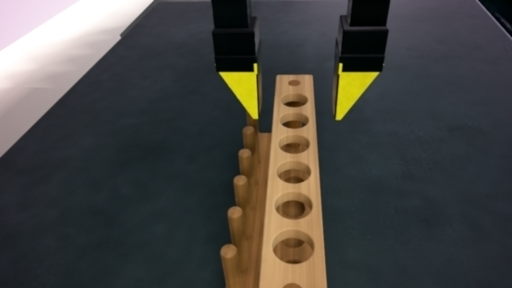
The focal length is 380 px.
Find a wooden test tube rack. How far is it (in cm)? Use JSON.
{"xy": [276, 224], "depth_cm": 22.1}
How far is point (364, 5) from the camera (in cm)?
18.6
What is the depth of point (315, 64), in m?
0.55
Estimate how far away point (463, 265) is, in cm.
28.8
